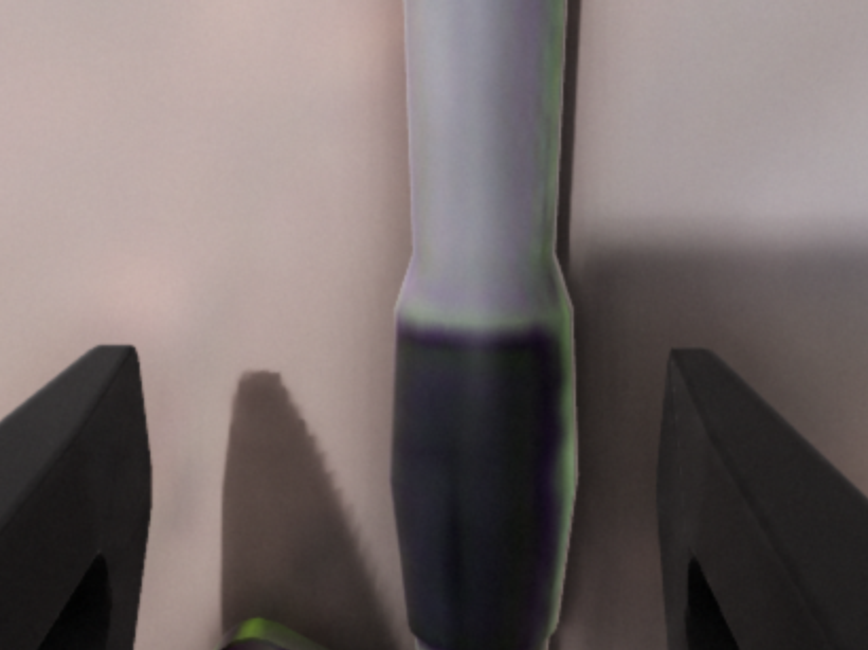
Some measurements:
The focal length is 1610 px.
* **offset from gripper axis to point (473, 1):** right 5 millimetres / up 21 millimetres
